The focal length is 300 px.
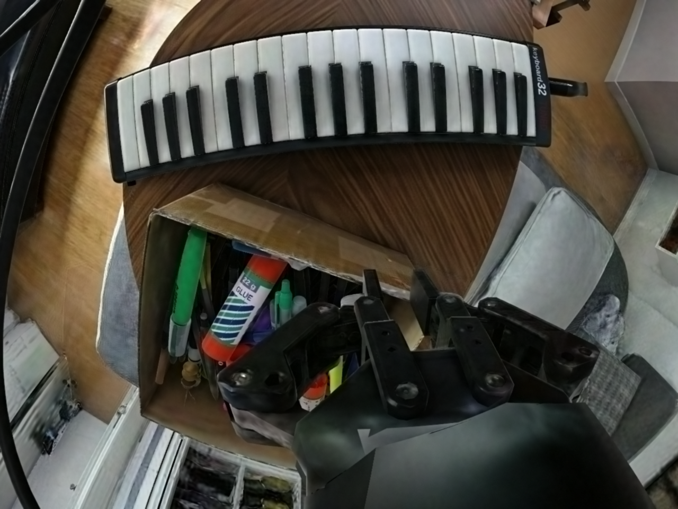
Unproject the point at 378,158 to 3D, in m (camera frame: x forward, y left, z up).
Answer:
(0.255, -0.035, 0.085)

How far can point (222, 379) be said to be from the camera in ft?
0.26

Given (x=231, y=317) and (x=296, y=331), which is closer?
(x=296, y=331)

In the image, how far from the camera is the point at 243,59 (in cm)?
18.4

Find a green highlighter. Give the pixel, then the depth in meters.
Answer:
(186, 300), 0.203 meters

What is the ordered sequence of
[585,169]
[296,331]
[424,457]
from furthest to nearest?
[585,169]
[296,331]
[424,457]

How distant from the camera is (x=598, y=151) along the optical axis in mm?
1164

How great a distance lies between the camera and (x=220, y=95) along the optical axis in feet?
0.63

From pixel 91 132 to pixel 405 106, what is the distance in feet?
5.17

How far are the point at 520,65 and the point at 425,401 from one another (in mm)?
267

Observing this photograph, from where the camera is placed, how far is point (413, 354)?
0.09 meters

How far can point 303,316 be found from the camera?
11.3 centimetres

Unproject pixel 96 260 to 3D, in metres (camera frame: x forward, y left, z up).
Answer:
(1.276, 1.340, -0.031)

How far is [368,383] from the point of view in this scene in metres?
0.08

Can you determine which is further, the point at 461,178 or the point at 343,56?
the point at 461,178

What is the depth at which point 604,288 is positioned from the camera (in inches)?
37.35

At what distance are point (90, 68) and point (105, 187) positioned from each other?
2.057 feet

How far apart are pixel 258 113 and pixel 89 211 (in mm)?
1583

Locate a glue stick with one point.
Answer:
(242,306)
